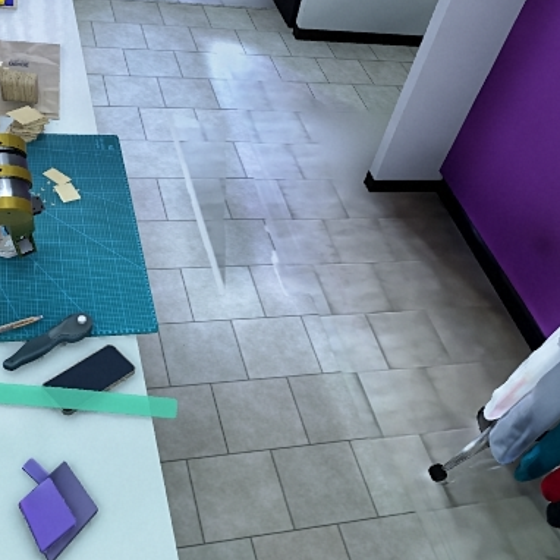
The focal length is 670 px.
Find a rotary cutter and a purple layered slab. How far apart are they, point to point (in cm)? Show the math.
Rotary cutter: pixel (74, 329), depth ≈ 114.4 cm
Purple layered slab: pixel (49, 506), depth ≈ 93.7 cm
Gap across the image ≈ 25.8 cm
Depth gap = 114.4 - 93.7 = 20.7 cm
Straight-line distance = sqrt(gap across the image^2 + depth gap^2) = sqrt(25.8^2 + 20.7^2) = 33.1 cm
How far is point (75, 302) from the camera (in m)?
1.207
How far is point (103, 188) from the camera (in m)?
1.419
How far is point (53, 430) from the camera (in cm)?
104.1
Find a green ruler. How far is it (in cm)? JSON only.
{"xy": [46, 400], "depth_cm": 105.7}
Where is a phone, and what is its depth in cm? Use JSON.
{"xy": [106, 373], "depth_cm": 111.3}
